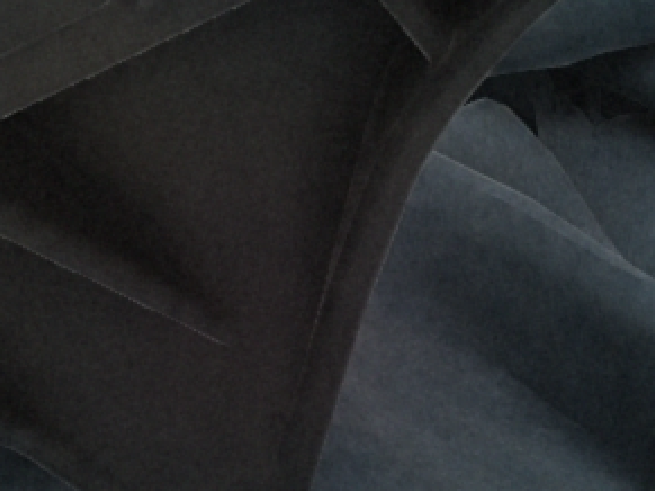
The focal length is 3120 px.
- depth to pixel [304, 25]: 0.24 m
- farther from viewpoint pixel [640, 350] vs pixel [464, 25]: pixel [640, 350]
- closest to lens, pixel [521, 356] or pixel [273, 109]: pixel [273, 109]
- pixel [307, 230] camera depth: 0.26 m
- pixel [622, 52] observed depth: 0.41 m
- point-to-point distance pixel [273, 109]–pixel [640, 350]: 0.12 m
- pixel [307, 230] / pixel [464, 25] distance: 0.04 m
